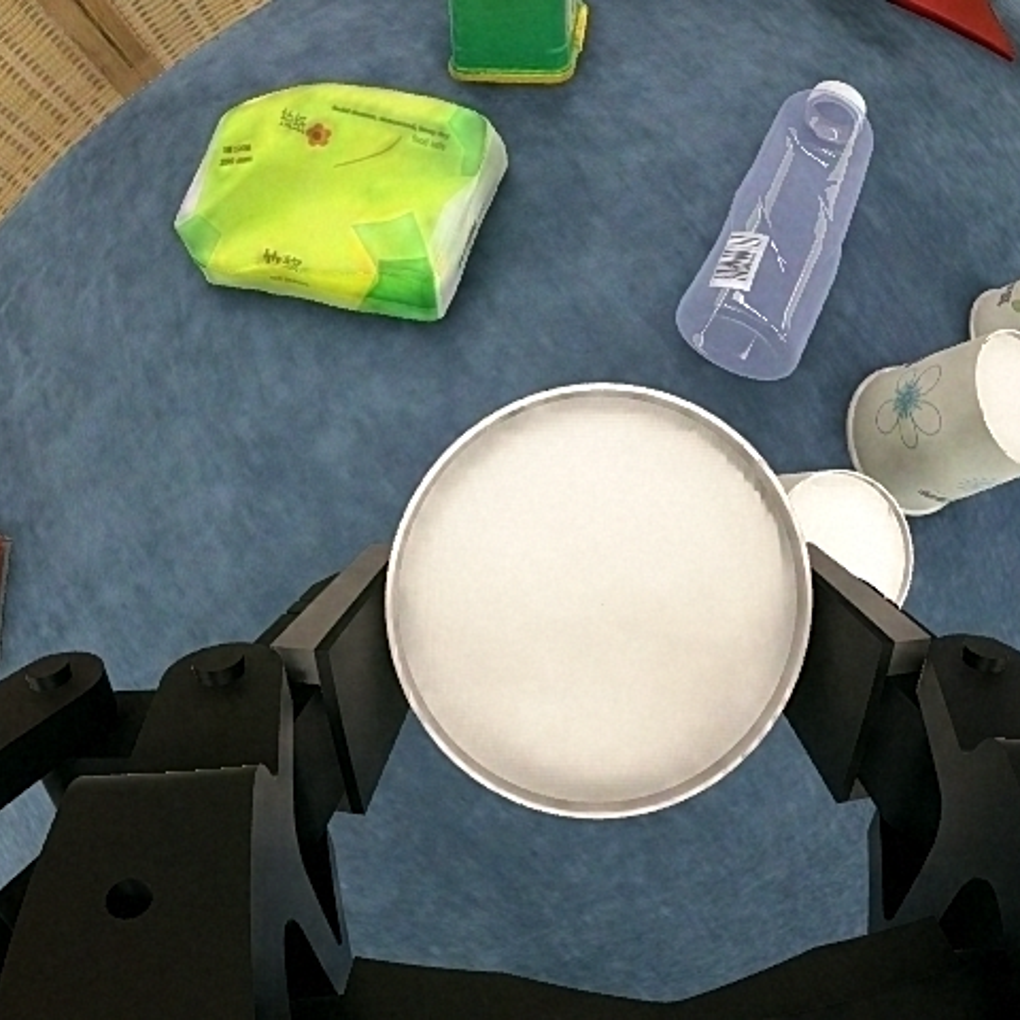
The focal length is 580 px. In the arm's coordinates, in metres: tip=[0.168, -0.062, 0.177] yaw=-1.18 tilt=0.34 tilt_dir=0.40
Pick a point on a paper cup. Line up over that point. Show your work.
Paper cup: at (963, 415)
Spot straight below the gripper: (573, 578)
Error right in the picture ≈ 0.139 m
Error up in the picture ≈ 0.056 m
Picture right, in the arm's axes = (cos(yaw), sin(yaw)) = (cos(-1.18), sin(-1.18)) = (0.381, -0.925)
Picture up, in the arm's axes = (-sin(yaw), cos(yaw)) = (0.925, 0.381)
Move = error right · picture right + error up · picture up = 0.139 · (0.381, -0.925) + 0.056 · (0.925, 0.381) = (0.105, -0.107) m
Goal = tip + move = (0.168, -0.062) + (0.105, -0.107) = (0.273, -0.169) m
Distance to move = √(0.105² + (-0.107)²) = 0.150 m
Lined up already (within 0.02 m)? 0.150 ≥ 0.02, so no
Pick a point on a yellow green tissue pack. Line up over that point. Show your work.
Yellow green tissue pack: at (351, 224)
Spot straight below the gripper: (573, 578)
Error right in the picture ≈ -0.095 m
Error up in the picture ≈ 0.146 m
Picture right, in the arm's axes = (cos(yaw), sin(yaw)) = (cos(-1.18), sin(-1.18)) = (0.381, -0.925)
Picture up, in the arm's axes = (-sin(yaw), cos(yaw)) = (0.925, 0.381)
Move = error right · picture right + error up · picture up = -0.095 · (0.381, -0.925) + 0.146 · (0.925, 0.381) = (0.099, 0.144) m
Goal = tip + move = (0.168, -0.062) + (0.099, 0.144) = (0.267, 0.082) m
Distance to move = √(0.099² + 0.144²) = 0.175 m
Lined up already (within 0.02 m)? 0.175 ≥ 0.02, so no
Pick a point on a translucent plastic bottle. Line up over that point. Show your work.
Translucent plastic bottle: at (808, 156)
Spot straight below the gripper: (573, 578)
Error right in the picture ≈ 0.102 m
Error up in the picture ≈ 0.180 m
Picture right, in the arm's axes = (cos(yaw), sin(yaw)) = (cos(-1.18), sin(-1.18)) = (0.381, -0.925)
Picture up, in the arm's axes = (-sin(yaw), cos(yaw)) = (0.925, 0.381)
Move = error right · picture right + error up · picture up = 0.102 · (0.381, -0.925) + 0.180 · (0.925, 0.381) = (0.205, -0.026) m
Goal = tip + move = (0.168, -0.062) + (0.205, -0.026) = (0.373, -0.088) m
Distance to move = √(0.205² + (-0.026)²) = 0.207 m
Lined up already (within 0.02 m)? 0.207 ≥ 0.02, so no
